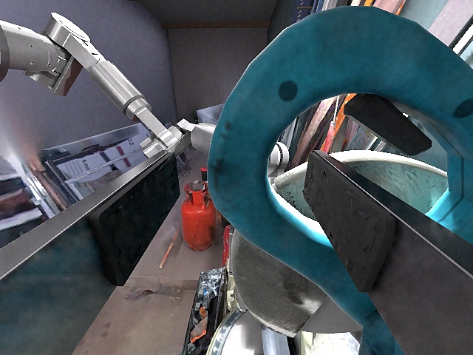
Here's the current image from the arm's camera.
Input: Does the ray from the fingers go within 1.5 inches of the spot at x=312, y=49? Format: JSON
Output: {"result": false}
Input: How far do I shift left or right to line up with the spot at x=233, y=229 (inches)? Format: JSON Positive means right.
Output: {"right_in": -0.6}
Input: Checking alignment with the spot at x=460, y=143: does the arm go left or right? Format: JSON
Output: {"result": "right"}
